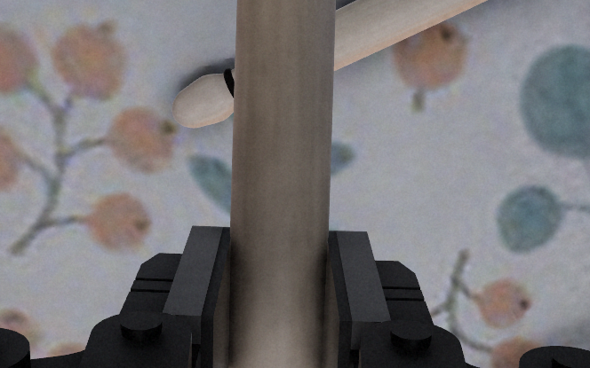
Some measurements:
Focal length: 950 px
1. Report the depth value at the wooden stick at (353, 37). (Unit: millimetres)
About 257mm.
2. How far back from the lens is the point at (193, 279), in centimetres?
Somewhere near 13.2cm.
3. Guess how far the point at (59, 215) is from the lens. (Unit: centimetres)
I'd say 29.7cm.
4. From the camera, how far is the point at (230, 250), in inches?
Roughly 5.9in.
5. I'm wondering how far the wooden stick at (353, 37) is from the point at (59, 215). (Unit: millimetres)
Straight line: 110mm.
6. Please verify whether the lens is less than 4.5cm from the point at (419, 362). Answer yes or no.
no
